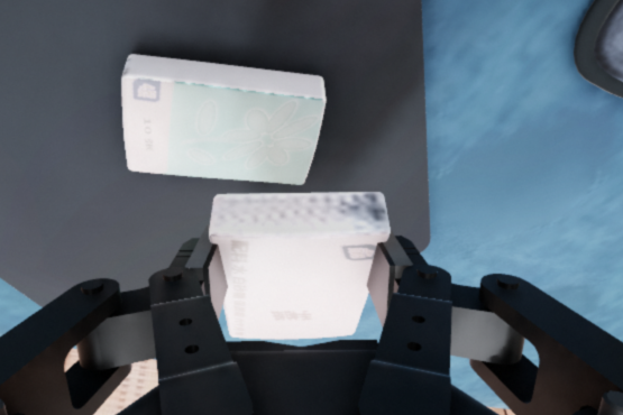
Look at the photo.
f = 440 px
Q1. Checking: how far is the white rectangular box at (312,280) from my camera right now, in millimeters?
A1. 151 millimetres.

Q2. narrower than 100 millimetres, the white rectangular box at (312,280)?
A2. Yes.

